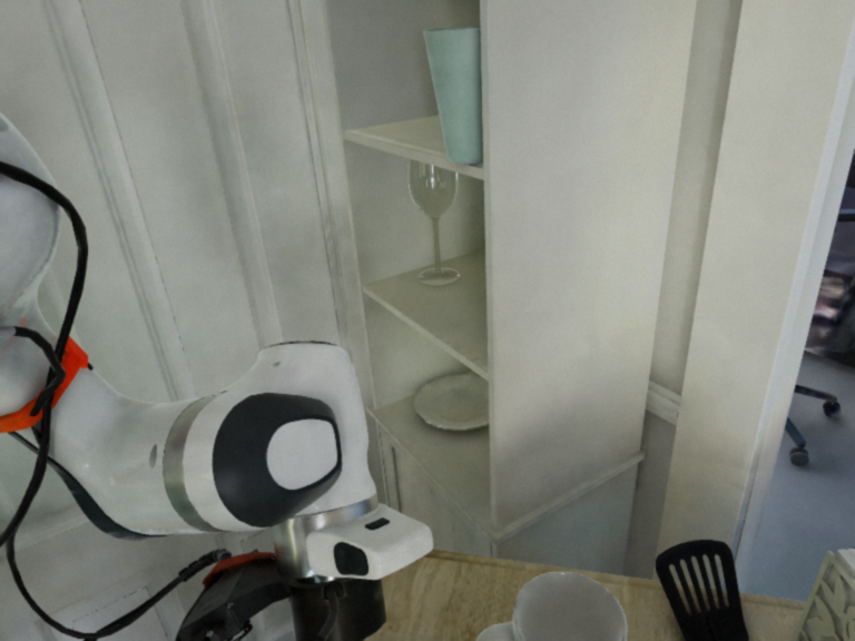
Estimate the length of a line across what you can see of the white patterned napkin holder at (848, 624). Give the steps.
True size ≈ 6.4 cm
Edge pixels: (823, 560), (823, 635)
Size in the image = 635 - 560 = 75 px
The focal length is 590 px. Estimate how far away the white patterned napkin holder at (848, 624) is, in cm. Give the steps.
Depth = focal length * true size / size in the image = 590 * 6.4 / 75 = 50.3 cm
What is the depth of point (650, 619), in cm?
61.8
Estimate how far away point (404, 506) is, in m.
1.144
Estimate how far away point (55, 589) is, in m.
1.076
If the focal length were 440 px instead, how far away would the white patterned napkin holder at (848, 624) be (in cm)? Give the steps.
Depth = focal length * true size / size in the image = 440 * 6.4 / 75 = 37.5 cm
